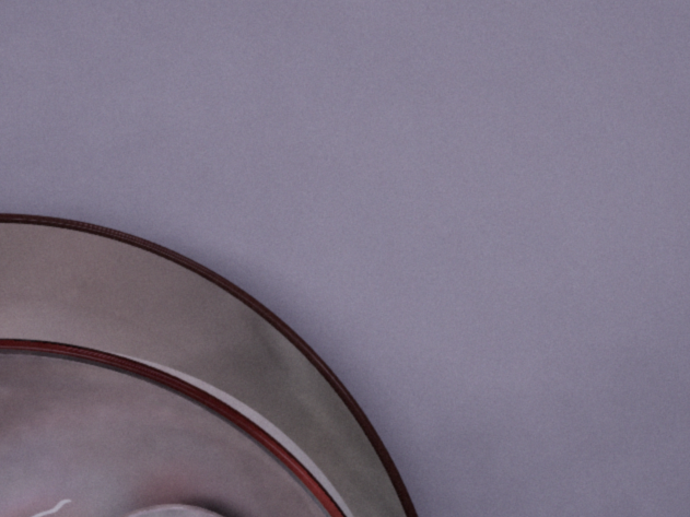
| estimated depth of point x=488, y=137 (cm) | 17.7 |
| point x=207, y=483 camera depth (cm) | 14.5 |
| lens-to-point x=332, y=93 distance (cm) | 17.9 |
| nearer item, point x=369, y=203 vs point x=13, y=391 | point x=13, y=391 |
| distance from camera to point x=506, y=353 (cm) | 17.0 |
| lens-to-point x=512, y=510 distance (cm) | 16.5 |
